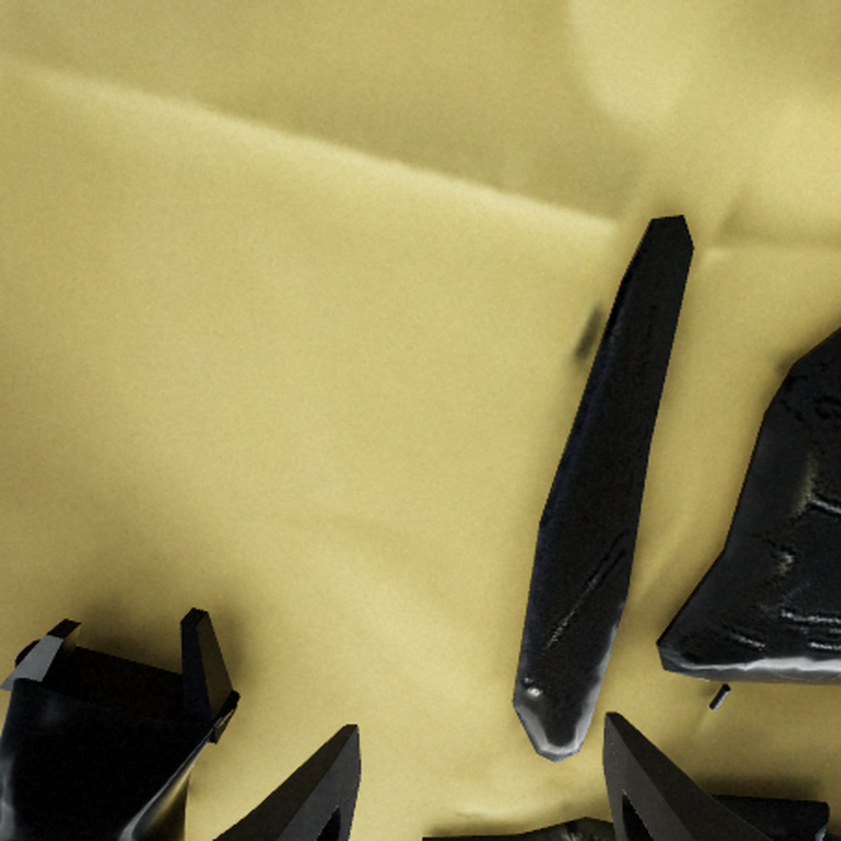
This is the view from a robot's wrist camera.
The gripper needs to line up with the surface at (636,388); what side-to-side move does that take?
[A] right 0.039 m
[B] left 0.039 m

A

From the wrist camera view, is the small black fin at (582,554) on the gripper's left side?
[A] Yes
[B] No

B

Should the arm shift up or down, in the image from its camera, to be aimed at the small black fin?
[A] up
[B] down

A

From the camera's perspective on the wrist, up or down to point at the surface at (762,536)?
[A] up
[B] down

A

